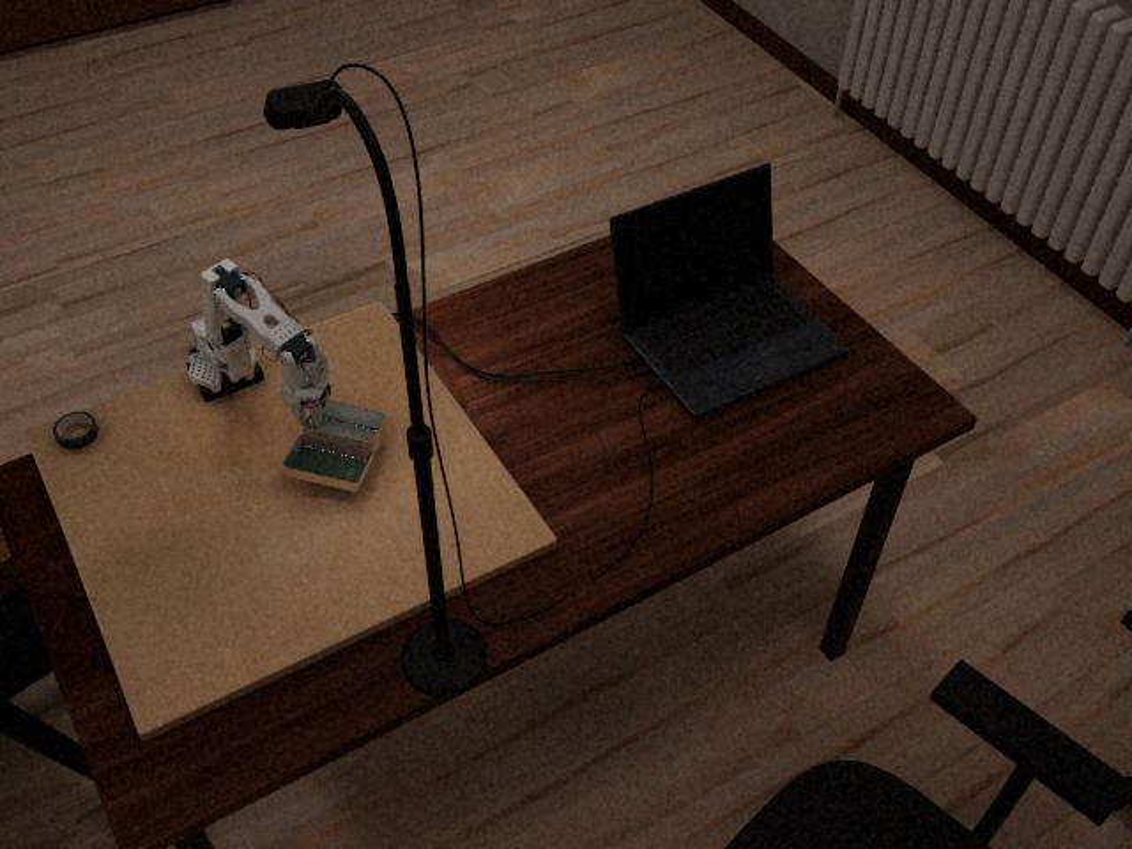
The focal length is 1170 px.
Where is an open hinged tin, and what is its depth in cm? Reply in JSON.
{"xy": [344, 451], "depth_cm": 175.6}
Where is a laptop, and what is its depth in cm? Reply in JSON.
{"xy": [685, 289], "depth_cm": 201.1}
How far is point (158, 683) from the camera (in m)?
1.520
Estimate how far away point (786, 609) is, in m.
2.528
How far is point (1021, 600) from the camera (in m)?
2.554
